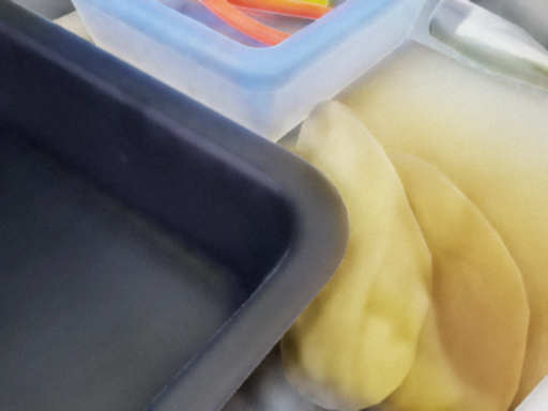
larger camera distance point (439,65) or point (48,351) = Point (439,65).
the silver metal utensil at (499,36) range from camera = 11.5 in.
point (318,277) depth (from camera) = 5.8 in.
